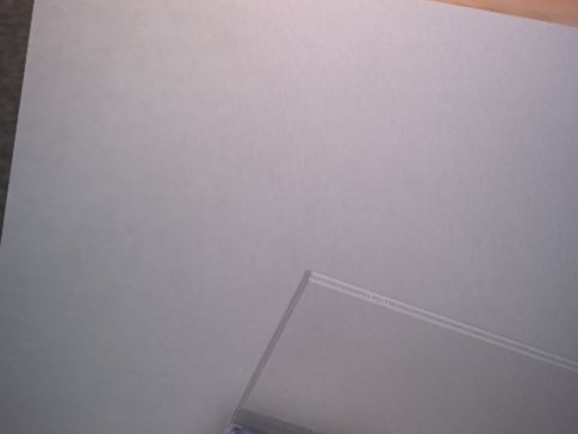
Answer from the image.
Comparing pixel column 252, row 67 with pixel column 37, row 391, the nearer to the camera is pixel column 37, row 391.
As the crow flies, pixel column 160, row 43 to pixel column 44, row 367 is 169 millimetres.
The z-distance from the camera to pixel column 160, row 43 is 372 millimetres.
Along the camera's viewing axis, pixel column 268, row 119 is 370 millimetres out.
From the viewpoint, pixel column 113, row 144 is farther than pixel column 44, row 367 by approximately 51 millimetres.
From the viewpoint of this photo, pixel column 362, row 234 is 356 millimetres away.
